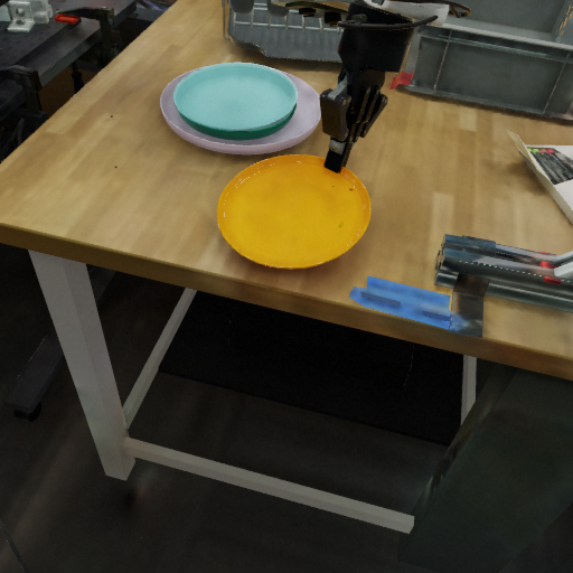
Input: Which one is less deep in the scene, the orange plate at <265, 210> or the light blue plate at <238, 95>?
A. the orange plate
B. the light blue plate
Output: A
Input: How far does the camera sit from the surface at <553, 74>?
A. 188.9 cm
B. 89.3 cm
Output: B
Input: Nearer to camera: the surface at <252, 244>, or the surface at <250, 129>?
A. the surface at <252, 244>
B. the surface at <250, 129>
Output: A
Input: What is the direct line distance between the orange plate at <265, 210> and the light blue plate at <238, 95>?
A. 31.0 cm
B. 16.8 cm
Output: A
Input: Which one is less deep in the scene, the green plate at <210, 132> or the surface at <353, 205>?
A. the surface at <353, 205>
B. the green plate at <210, 132>
Output: A
Input: Report the depth value at the surface at <326, 162>.
A. 133.6 cm
B. 258.4 cm
C. 500.0 cm
D. 69.0 cm
Output: D
Input: Judging from the image, how far is the surface at <326, 162> from the green plate at <210, 132>?
A. 20.5 cm
B. 13.6 cm
Output: A
